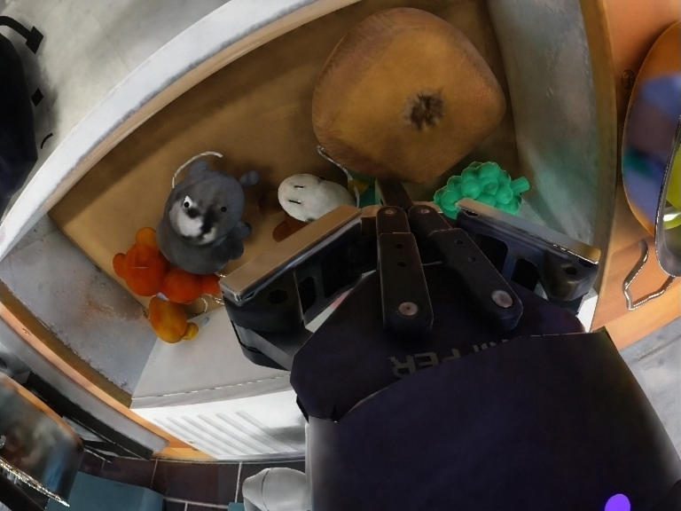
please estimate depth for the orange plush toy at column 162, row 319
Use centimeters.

22.1 cm

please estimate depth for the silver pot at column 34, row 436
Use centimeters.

12.4 cm

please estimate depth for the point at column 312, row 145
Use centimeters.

17.9 cm

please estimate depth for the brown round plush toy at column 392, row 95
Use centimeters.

10.4 cm

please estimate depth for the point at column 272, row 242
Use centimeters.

22.6 cm

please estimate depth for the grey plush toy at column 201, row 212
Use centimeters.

14.7 cm

